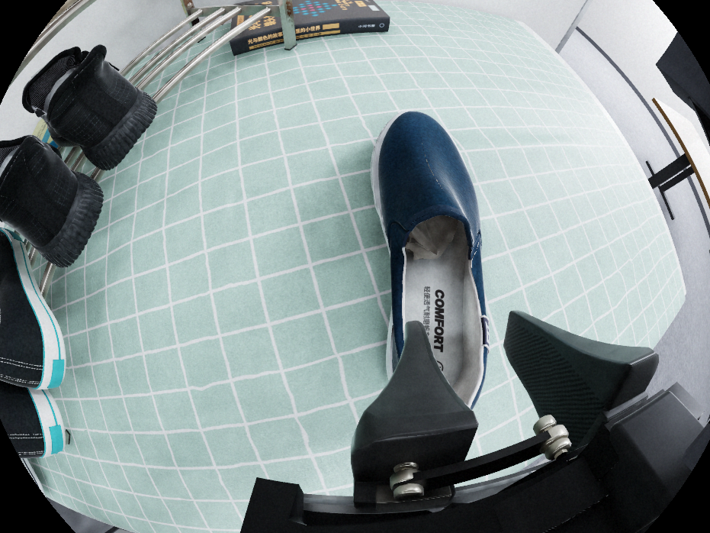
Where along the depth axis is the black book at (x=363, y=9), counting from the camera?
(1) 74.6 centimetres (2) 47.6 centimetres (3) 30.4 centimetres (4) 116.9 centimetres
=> 3
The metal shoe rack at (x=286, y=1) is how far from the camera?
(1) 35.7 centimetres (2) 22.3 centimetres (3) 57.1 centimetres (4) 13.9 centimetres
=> 2
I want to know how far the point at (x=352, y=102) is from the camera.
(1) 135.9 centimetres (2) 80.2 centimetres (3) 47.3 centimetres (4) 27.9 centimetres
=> 4
